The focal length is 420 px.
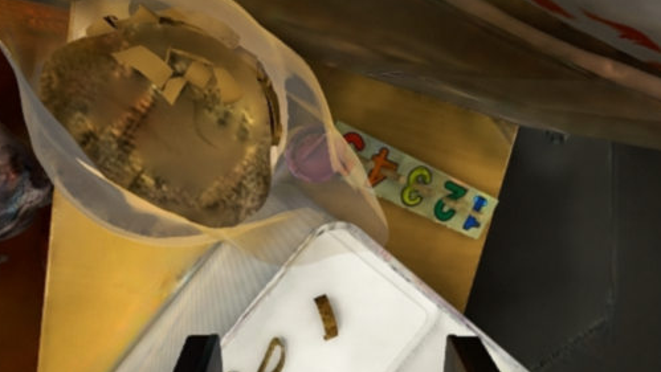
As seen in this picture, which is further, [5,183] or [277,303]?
[277,303]

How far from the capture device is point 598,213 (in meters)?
0.450

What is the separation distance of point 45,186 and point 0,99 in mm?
122

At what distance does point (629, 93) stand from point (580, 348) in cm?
36.4

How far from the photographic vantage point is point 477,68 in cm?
21.3

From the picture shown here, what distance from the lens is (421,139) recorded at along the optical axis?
440mm

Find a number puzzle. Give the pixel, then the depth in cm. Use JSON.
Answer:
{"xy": [380, 167], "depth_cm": 41.8}

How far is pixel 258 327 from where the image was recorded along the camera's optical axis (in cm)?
42.9

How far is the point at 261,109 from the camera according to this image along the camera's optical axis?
24.2 cm

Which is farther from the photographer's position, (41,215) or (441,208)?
(41,215)

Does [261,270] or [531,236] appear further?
[531,236]

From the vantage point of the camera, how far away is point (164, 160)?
23.9 cm

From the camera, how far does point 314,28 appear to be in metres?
0.233

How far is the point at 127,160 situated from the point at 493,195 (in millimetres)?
391

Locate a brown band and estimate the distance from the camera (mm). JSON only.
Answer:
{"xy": [278, 370], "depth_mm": 439}

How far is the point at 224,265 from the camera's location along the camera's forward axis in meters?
0.345

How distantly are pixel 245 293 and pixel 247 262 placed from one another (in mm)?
37

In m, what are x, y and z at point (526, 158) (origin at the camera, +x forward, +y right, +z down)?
(0.545, 0.244, -0.035)

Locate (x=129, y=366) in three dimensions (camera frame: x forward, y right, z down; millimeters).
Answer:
(368, -178, 159)
